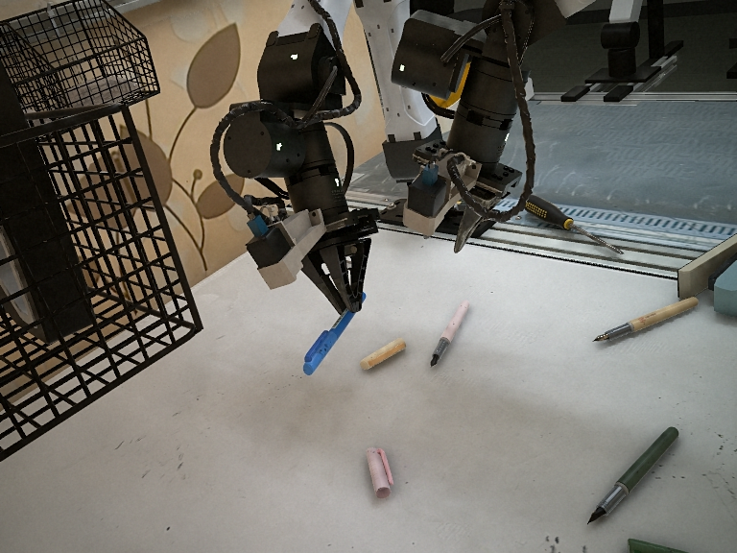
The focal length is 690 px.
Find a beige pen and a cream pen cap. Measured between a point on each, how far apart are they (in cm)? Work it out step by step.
Beige pen: pixel (635, 323), depth ≈ 71.3 cm
Cream pen cap: pixel (368, 364), depth ≈ 76.6 cm
Gap in the image plane ≈ 28.0 cm
Depth gap = 76.6 - 71.3 = 5.3 cm
Distance = √(gap in the image plane² + depth gap²) = √(28.0² + 5.3²) = 28.5 cm
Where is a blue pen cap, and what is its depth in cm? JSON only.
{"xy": [328, 339], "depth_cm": 68.4}
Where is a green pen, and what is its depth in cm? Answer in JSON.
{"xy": [630, 475], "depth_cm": 54.9}
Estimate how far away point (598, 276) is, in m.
0.823
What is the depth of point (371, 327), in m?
0.845
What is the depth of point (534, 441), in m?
0.621
